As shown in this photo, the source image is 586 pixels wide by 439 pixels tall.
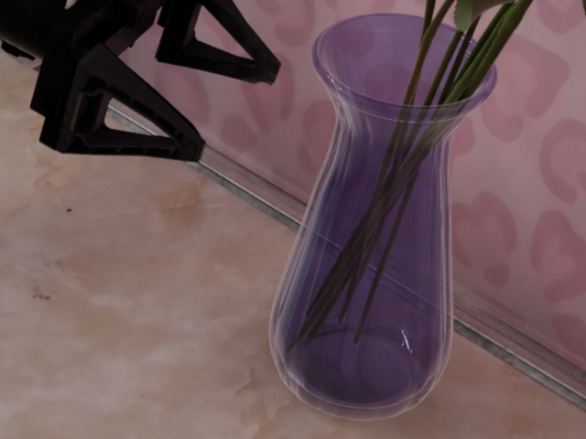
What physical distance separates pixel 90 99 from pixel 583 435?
13.60 inches

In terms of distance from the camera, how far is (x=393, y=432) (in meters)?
1.241

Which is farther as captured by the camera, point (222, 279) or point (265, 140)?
point (265, 140)

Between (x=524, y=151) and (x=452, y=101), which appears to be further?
(x=524, y=151)

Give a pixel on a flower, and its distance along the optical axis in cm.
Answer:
[437, 18], 106.2 cm

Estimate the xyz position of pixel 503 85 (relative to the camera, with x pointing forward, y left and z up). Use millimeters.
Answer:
(1348, -130, 83)

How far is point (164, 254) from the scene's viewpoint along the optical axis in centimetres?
135.5

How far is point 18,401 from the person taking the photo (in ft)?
4.029

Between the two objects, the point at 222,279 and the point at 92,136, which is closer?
the point at 92,136

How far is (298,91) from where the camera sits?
4.840 ft

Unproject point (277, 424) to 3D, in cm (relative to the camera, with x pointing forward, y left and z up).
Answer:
(123.6, 0.9, -11.6)

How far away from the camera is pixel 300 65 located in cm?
146.5

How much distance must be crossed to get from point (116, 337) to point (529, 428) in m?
0.247

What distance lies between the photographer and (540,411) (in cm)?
127.1

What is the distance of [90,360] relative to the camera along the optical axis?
1264 millimetres

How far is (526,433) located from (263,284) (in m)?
0.195

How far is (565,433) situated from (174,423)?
0.740 feet

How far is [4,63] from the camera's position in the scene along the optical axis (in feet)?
4.972
